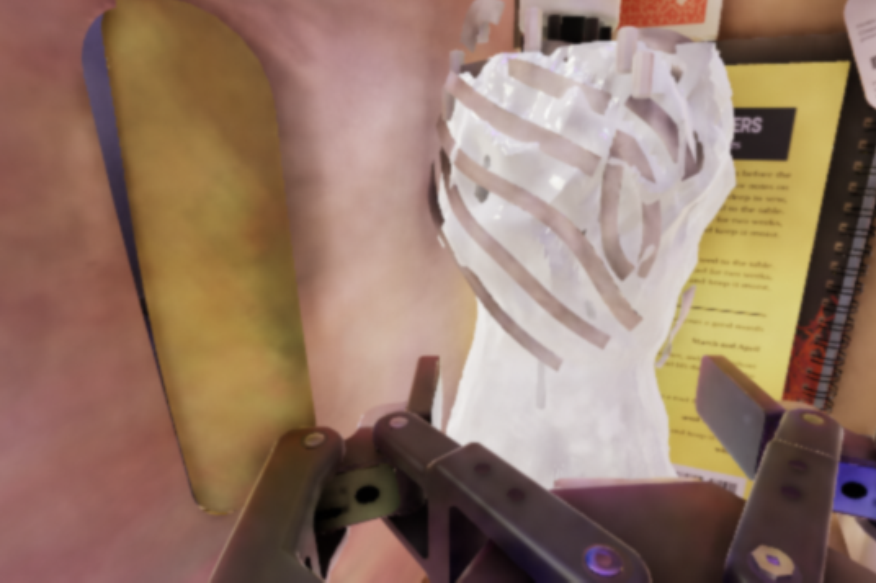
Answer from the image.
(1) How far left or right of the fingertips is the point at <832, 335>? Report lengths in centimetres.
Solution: 13.1 centimetres right, roughly.
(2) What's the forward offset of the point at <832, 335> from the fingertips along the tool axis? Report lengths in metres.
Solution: 0.042 metres along the approach axis.
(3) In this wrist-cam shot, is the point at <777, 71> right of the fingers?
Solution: yes
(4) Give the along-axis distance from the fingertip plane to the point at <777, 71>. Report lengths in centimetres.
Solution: Close to 3.4 centimetres.
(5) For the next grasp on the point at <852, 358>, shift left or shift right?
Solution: Right for the point at <852, 358>.
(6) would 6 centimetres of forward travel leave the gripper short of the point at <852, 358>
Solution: no
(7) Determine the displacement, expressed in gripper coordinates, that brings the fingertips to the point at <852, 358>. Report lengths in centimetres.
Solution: You'd move 14.8 centimetres right, 2.2 centimetres down and 4.7 centimetres forward.
